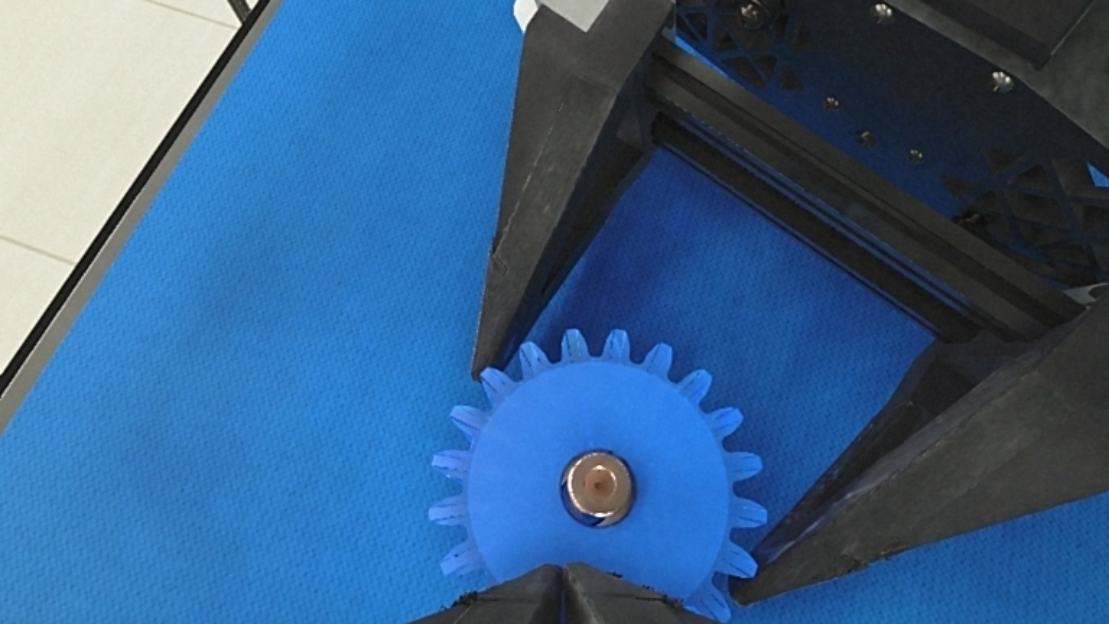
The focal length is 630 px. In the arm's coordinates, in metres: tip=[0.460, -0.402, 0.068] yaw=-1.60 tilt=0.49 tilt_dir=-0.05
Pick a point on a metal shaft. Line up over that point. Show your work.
Metal shaft: pixel (599, 483)
Going straight down, the gripper lands at: (562, 577)
Gap right in the picture ~ 0.008 m
Gap up in the picture ~ 0.016 m
Picture right, in the arm's axes = (cos(yaw), sin(yaw)) = (cos(-1.60), sin(-1.60)) = (-0.029, -1.000)
Picture up, in the arm's axes = (-sin(yaw), cos(yaw)) = (1.000, -0.029)
Move = gap right * picture right + gap up * picture up = 0.008 * (-0.029, -1.000) + 0.016 * (1.000, -0.029) = (0.016, -0.008) m
Target = tip + move = (0.460, -0.402) + (0.016, -0.008) = (0.476, -0.410) m
Distance to move = sqrt(0.016**2 + (-0.008)**2) = 0.018 m
Lined up before moving (within 0.02 m)? 0.018 < 0.02, so yes
